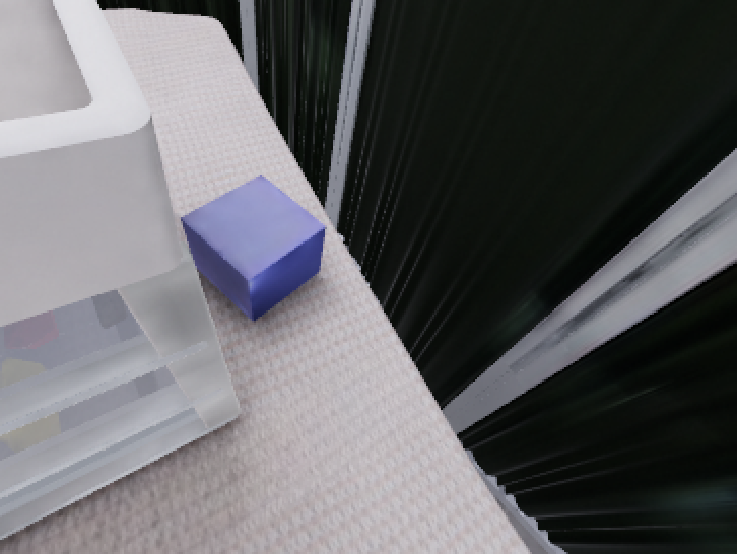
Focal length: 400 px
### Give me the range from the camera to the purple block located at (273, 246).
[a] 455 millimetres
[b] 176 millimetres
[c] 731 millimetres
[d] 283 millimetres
d

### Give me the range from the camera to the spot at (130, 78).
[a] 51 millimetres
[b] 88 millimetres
b

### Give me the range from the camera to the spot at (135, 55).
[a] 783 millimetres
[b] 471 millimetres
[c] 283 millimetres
b

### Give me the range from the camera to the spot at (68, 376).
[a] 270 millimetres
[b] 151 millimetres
b

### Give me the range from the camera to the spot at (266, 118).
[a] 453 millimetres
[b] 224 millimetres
a

